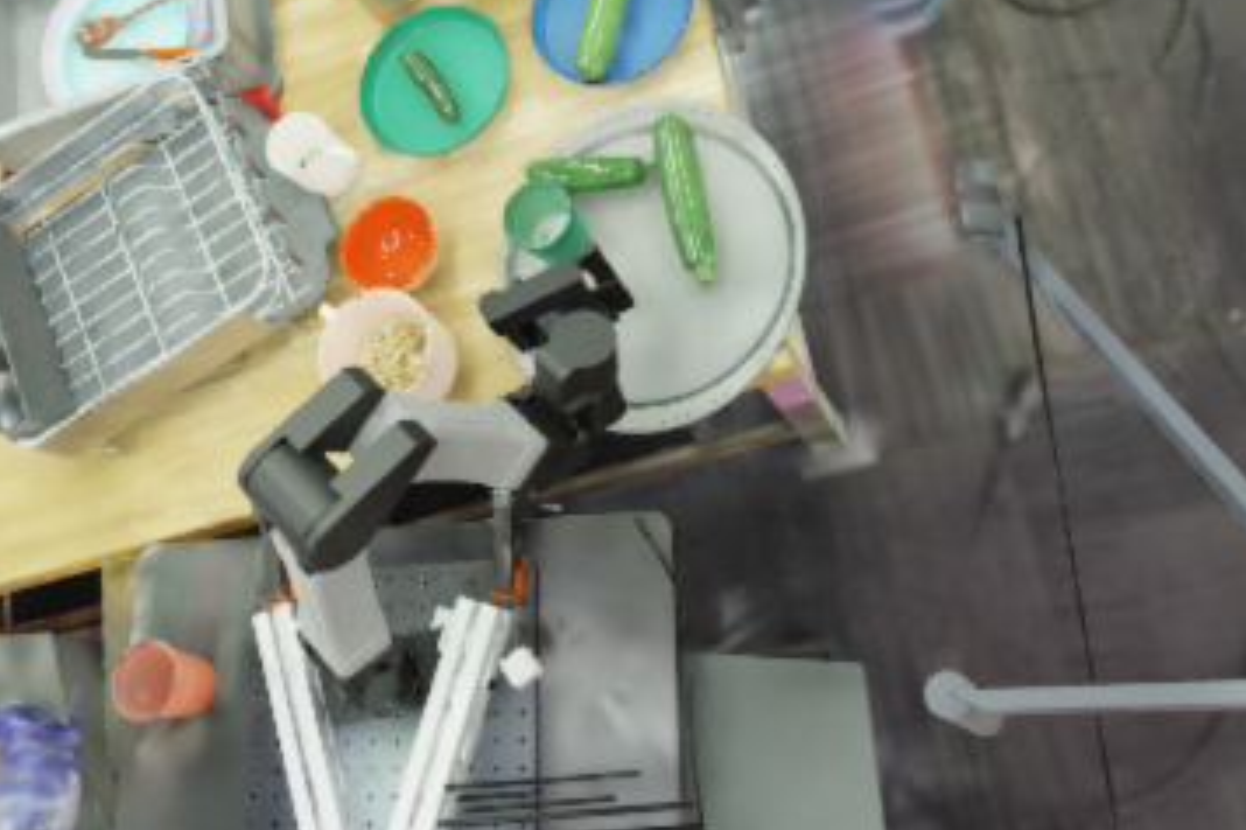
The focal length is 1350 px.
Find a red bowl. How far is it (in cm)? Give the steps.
Location: (400, 253)
Endpoints: (343, 243), (436, 243)
Apparent size = 436 − 343 = 93 px
Physical size ≈ 10.0 cm
Distance = focal length × physical size ÷ apparent size = 1350 × 10.0 ÷ 93 = 145.2 cm
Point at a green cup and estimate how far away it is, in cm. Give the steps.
Location: (561, 211)
Endpoints: (525, 248), (573, 199)
Apparent size = √((573 − 525)² + (248 − 199)²) = 69 px
Physical size ≈ 7.3 cm
Distance = focal length × physical size ÷ apparent size = 1350 × 7.3 ÷ 69 = 142.8 cm
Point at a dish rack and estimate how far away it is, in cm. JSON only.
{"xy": [232, 229], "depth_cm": 153.5}
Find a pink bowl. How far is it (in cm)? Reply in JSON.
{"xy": [348, 334], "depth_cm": 141.6}
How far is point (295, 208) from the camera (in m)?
1.52
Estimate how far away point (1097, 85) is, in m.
2.02
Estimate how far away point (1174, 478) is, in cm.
185.1
